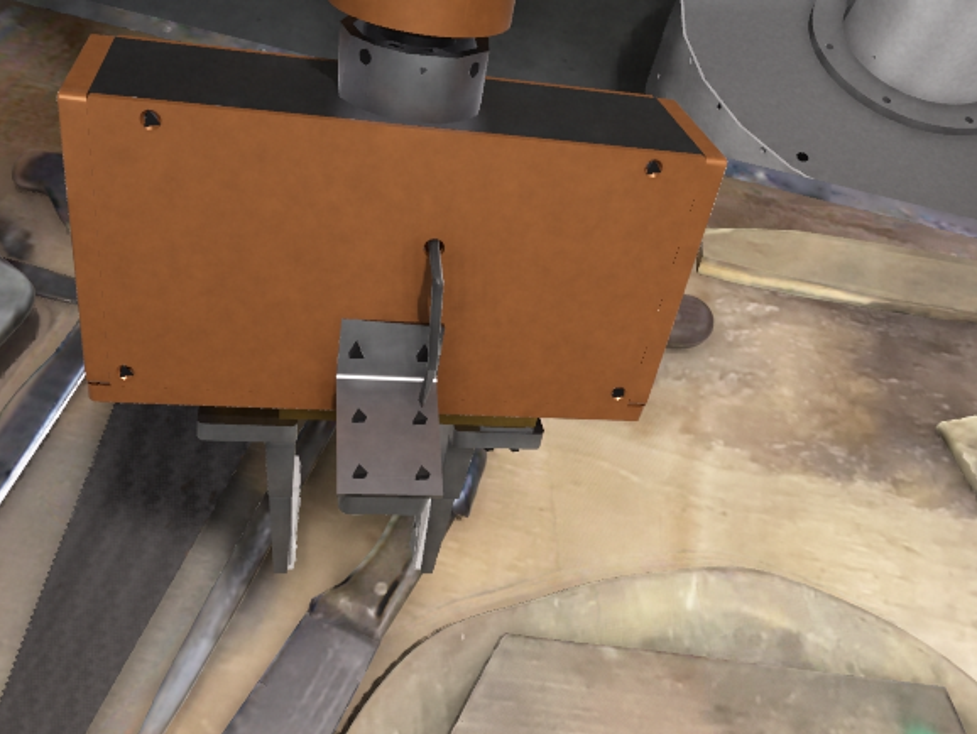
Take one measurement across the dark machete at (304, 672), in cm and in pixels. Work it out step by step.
True size ≈ 4.7 cm
Opposite edges: (277, 654), (349, 702)
Apparent size = √((349 − 277)² + (702 − 654)²) = 87 px
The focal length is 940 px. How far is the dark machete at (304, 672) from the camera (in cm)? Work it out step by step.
Distance from the camera = focal length × true size / apparent size = 940 × 4.7 / 87 = 50.8 cm
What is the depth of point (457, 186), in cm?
22.6
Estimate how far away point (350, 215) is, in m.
0.23
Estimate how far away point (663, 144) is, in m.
0.23
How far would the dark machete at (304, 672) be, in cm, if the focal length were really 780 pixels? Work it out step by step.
Distance from the camera = focal length × true size / apparent size = 780 × 4.7 / 87 = 42.1 cm
